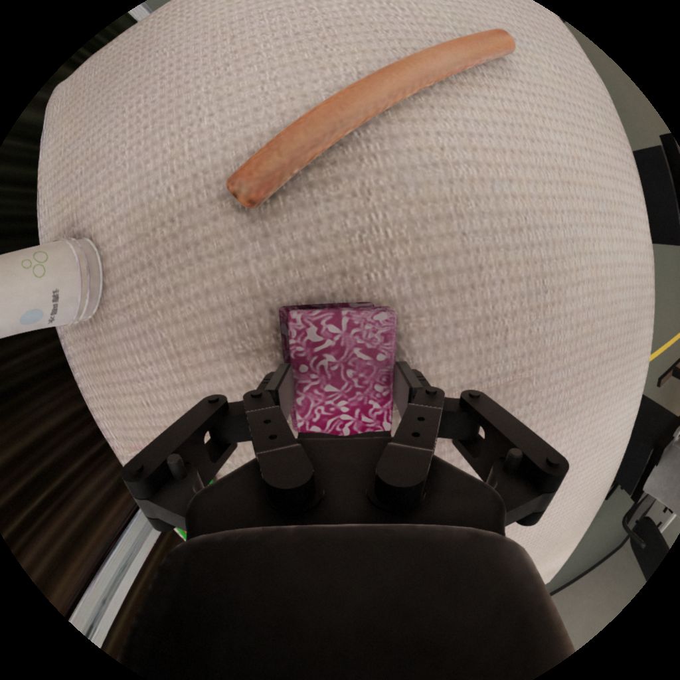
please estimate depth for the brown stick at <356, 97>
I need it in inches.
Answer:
4.0 in
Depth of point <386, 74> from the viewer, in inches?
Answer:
3.8 in
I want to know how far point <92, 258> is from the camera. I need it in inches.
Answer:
5.5 in
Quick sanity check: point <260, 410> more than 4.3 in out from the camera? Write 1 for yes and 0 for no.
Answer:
0
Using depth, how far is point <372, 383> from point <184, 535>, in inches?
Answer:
10.6 in
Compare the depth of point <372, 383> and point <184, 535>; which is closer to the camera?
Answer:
Point <372, 383>
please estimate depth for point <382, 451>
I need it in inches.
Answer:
2.9 in
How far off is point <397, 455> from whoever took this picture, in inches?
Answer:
2.4 in
